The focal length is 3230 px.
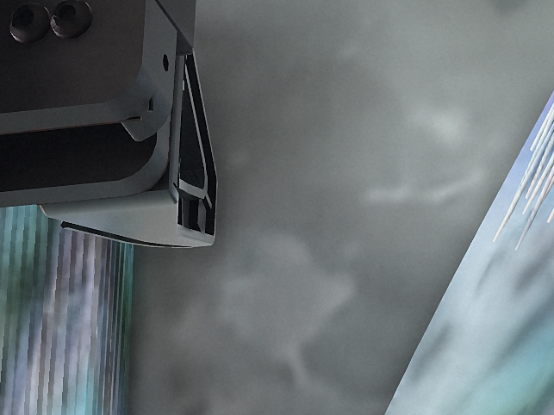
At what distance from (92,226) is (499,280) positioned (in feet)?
0.228

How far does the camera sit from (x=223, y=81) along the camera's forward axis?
563mm

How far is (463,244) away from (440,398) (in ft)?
0.130

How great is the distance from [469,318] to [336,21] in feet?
0.246

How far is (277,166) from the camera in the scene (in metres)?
0.553

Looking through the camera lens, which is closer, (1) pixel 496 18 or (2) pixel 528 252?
(2) pixel 528 252

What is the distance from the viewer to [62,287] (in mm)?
536

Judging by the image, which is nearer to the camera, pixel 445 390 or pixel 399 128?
pixel 445 390

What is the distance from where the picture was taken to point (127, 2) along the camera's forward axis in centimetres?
43.9

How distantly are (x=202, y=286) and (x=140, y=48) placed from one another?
0.118m

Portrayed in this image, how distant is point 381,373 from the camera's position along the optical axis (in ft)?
1.742

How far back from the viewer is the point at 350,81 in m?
0.556

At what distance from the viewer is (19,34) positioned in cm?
44.0

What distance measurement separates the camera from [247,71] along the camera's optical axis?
1.846ft

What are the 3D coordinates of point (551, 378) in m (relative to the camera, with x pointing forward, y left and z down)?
(0.501, -0.043, 0.027)

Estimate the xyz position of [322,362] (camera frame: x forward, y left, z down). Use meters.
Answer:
(0.535, -0.008, 0.026)

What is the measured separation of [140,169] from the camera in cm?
45.1

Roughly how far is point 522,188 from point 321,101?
0.052 m

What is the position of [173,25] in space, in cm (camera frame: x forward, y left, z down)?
(44.8, 1.4, -2.5)
